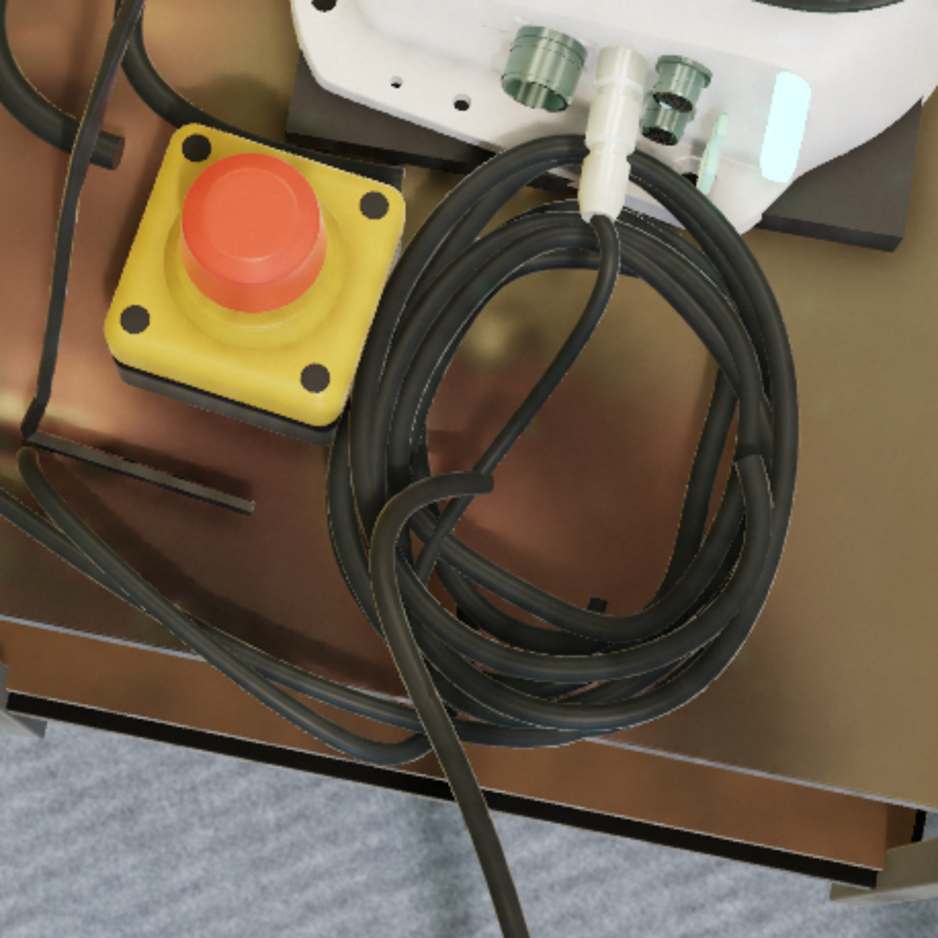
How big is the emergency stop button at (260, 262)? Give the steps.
Actual size ≈ 8.5 cm
Opposite edges: (210, 411), (296, 155)
Size in pixels = sqrt((296 - 210)^2 + (411 - 155)^2) = 270 px
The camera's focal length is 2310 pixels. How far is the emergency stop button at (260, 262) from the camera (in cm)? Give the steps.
Distance from the camera = focal length * actual size / size in pixels = 2310 * 8.5 / 270 = 72.7 cm
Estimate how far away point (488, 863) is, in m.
0.638
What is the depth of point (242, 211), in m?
0.643
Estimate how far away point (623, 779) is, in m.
1.159
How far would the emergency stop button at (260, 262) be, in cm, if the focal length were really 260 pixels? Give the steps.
Distance from the camera = focal length * actual size / size in pixels = 260 * 8.5 / 270 = 8.2 cm
